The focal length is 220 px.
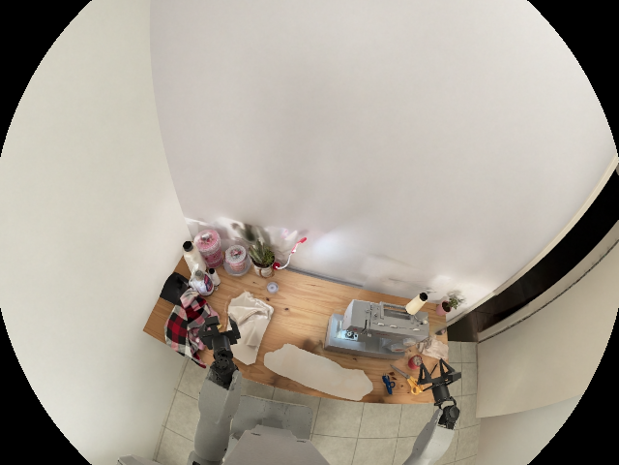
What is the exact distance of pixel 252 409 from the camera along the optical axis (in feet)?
3.426

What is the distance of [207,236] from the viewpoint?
3.303 feet

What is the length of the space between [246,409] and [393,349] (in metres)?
1.002

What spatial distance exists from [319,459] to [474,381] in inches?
92.44

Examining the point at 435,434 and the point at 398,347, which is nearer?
the point at 435,434

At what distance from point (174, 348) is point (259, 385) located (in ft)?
2.901

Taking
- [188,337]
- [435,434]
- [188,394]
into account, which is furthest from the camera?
[188,394]

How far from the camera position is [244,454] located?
0.739 ft

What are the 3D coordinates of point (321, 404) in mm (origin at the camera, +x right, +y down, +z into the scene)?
(92, 1307, 1313)

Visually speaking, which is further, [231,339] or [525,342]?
[525,342]

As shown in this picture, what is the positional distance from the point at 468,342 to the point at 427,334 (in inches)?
69.99

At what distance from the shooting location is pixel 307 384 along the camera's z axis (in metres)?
0.810

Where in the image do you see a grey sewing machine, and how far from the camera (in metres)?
(378,323), 0.765 metres

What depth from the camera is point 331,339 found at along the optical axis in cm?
88.8

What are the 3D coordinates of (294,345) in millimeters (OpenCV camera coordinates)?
(-69, 522, 923)

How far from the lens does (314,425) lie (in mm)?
1190

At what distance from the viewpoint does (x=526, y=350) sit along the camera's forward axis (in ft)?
3.341

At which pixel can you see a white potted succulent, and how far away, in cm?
[263, 267], 105.3 cm

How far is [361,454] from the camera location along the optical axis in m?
1.031
